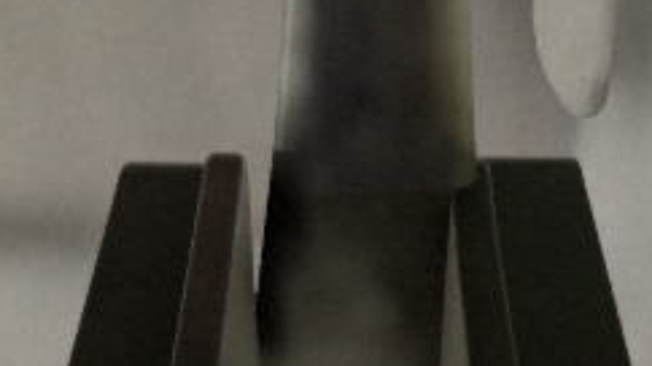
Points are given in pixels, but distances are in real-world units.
Tell me the distance between the point at (284, 135) and the point at (435, 12).
=> Around 11 mm
Tell me the distance between the point at (305, 154) and the point at (173, 4).
=> Around 79 mm
Tell me the distance between the point at (335, 348) and the point at (612, 165).
=> Around 64 mm
depth of the point at (284, 135)
=> Around 74 mm
distance from camera to the point at (435, 12)?
=> Around 67 mm
